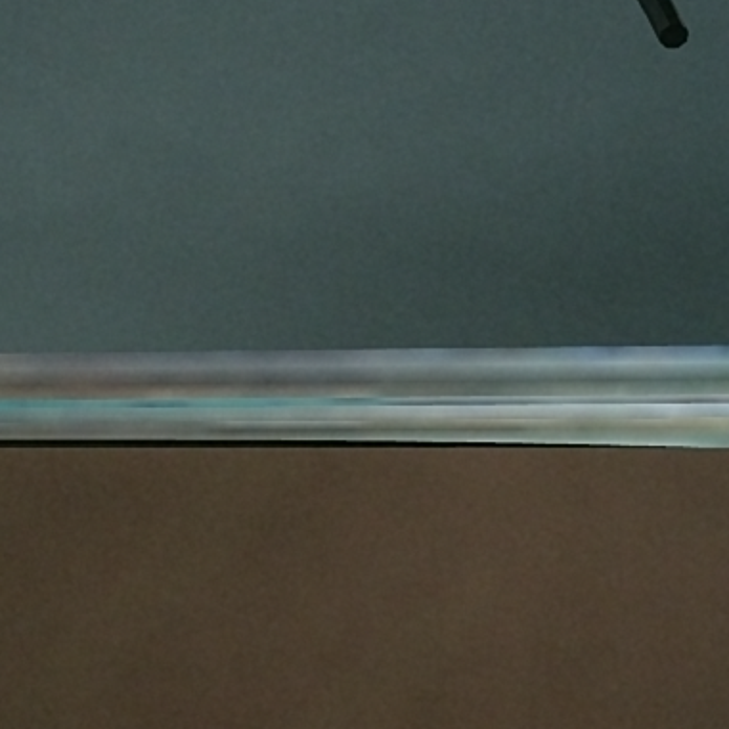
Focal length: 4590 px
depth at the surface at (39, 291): 4.8 feet.
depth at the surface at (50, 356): 1.8 feet.
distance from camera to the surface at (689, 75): 4.7 feet.
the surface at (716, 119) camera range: 4.7 feet.
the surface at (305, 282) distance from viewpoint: 4.7 feet.
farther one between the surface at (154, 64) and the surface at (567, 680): The surface at (154, 64).
